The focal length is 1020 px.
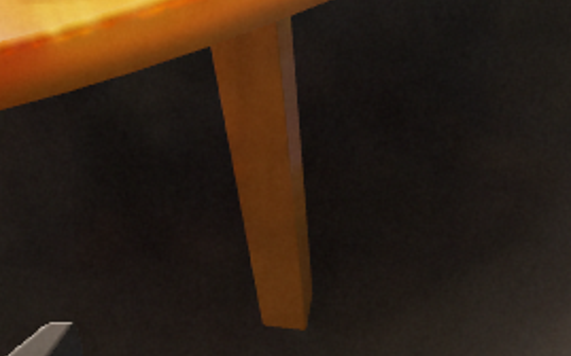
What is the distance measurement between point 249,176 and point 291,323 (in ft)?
0.880

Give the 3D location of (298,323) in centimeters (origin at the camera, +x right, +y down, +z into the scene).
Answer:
(1.3, 14.1, 99.4)

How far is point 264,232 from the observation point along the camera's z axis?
0.843 meters

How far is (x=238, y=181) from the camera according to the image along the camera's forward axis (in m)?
0.779

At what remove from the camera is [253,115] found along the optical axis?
0.700 meters

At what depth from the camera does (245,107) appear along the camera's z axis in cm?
69.3

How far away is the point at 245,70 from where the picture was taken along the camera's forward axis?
65.9 centimetres

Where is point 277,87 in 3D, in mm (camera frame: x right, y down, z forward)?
(-5, -59, 669)

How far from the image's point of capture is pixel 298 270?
89.5 cm

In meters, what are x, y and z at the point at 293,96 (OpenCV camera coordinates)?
(0.006, -0.058, 0.728)

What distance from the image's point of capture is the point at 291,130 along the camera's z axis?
28.98 inches

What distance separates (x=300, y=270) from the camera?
0.897 metres

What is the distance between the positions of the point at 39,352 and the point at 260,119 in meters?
0.600

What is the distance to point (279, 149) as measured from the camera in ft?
2.400
